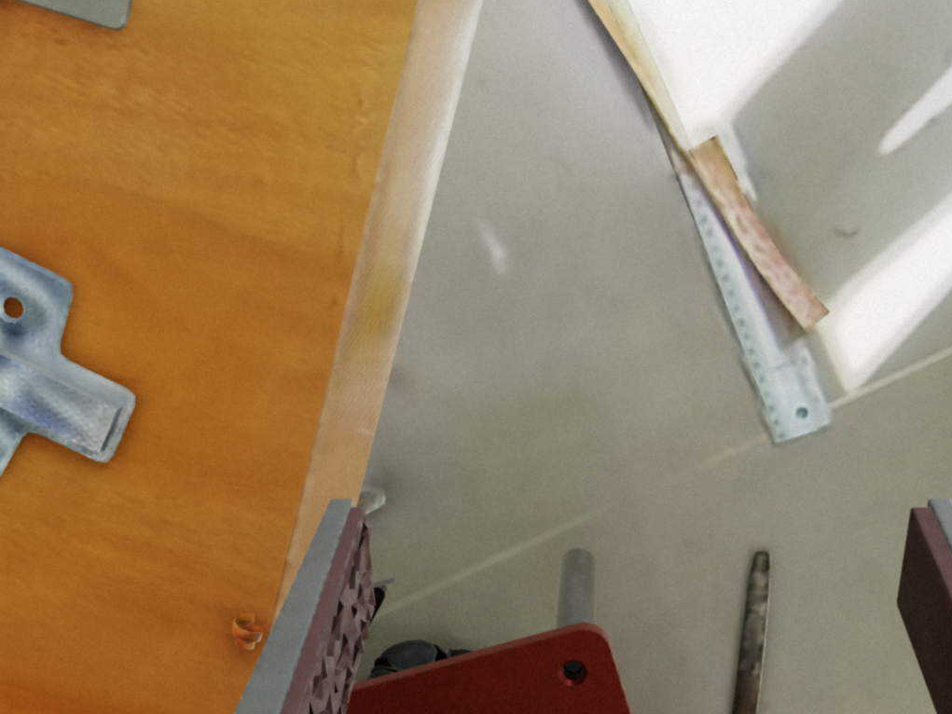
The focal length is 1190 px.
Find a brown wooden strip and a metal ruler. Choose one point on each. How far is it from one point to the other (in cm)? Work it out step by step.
Brown wooden strip: at (751, 235), depth ≈ 74.2 cm
Metal ruler: at (739, 286), depth ≈ 75.2 cm
Difference in the image plane ≈ 3.1 cm
Depth difference = 75.2 - 74.2 = 1.0 cm
Straight-line distance = √(difference in the image plane² + depth difference²) = √(3.1² + 1.0²) = 3.3 cm
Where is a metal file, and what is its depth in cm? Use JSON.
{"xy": [741, 696], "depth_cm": 82.1}
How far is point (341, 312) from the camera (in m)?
0.28
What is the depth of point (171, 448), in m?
0.29
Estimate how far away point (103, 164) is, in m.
0.27
